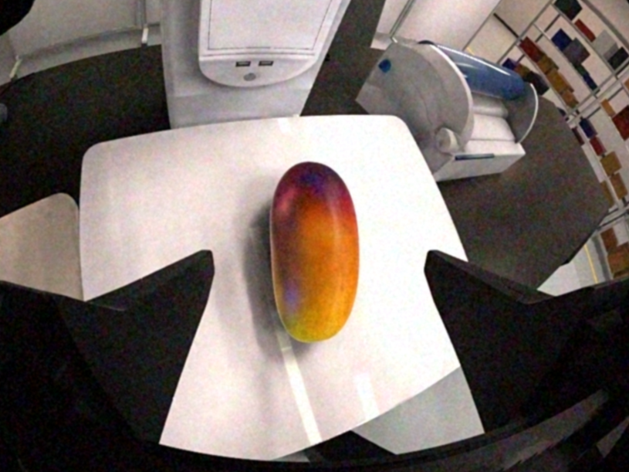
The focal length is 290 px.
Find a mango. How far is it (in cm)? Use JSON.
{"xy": [300, 240], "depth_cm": 17.9}
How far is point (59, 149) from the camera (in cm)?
29.9
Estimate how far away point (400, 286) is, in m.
0.24
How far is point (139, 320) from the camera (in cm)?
6.0
